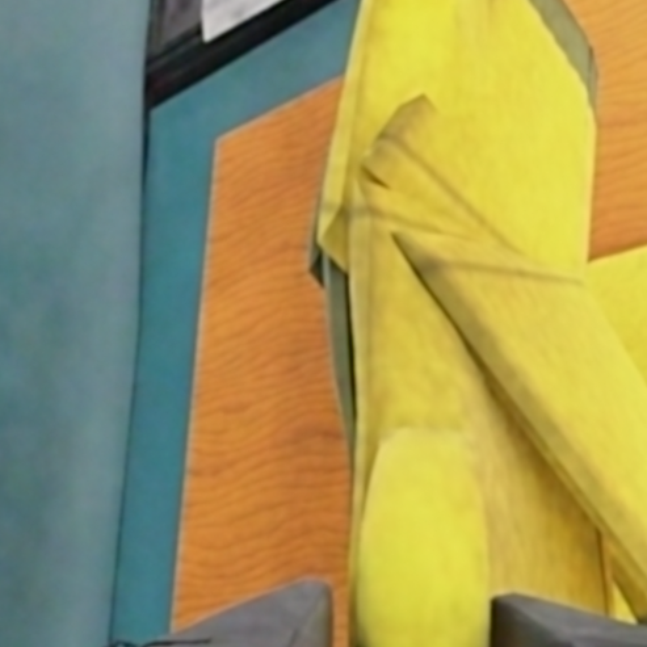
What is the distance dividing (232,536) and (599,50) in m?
0.204

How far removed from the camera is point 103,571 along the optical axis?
56.1 cm

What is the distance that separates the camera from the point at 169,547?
54.7 centimetres

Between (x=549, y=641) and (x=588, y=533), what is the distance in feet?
0.265

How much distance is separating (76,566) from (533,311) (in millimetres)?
441

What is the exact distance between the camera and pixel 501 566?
141mm

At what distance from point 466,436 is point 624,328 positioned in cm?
18.8

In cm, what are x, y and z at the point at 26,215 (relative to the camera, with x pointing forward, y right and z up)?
(63.0, -17.1, 6.2)

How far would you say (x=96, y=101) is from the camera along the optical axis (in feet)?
2.274

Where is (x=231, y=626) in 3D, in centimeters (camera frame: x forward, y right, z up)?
(9.1, -0.7, -2.4)

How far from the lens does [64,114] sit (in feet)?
2.220

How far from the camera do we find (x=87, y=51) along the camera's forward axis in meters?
0.707

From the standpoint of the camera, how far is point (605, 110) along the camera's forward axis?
1.144ft

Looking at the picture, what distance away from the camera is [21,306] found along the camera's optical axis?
0.606 meters

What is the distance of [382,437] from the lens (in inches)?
5.06

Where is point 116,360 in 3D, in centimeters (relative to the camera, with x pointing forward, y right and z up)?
(62.0, -11.6, -2.0)

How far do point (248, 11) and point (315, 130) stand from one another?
25.8 centimetres
